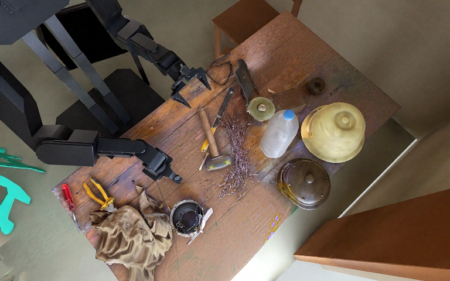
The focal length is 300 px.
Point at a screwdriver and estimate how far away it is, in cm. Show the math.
Location: (64, 187)
Opposite edges: (63, 184), (79, 234)
Apparent size = sqrt((79 - 63)^2 + (234 - 184)^2) = 52 px
Real size ≈ 19.8 cm
Depth = focal length * real size / apparent size = 300 * 19.8 / 52 = 114.2 cm
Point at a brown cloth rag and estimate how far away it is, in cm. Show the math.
Location: (154, 233)
Opposite edges: (98, 241), (170, 228)
Apparent size = sqrt((170 - 98)^2 + (241 - 228)^2) = 73 px
Real size ≈ 25.5 cm
Depth = focal length * real size / apparent size = 300 * 25.5 / 73 = 104.8 cm
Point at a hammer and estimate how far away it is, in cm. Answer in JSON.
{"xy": [209, 164], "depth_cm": 117.6}
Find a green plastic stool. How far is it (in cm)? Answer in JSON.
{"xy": [7, 201], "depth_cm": 179.2}
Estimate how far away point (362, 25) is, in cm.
183.5
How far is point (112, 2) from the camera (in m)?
1.04
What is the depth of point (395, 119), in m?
2.14
